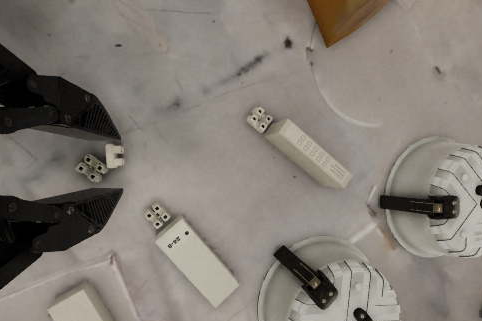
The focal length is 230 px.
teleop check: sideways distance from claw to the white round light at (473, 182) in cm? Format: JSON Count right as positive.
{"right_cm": 37.7}
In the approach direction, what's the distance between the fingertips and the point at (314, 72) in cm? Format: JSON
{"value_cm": 9.5}
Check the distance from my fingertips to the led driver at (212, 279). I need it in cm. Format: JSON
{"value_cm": 15.4}
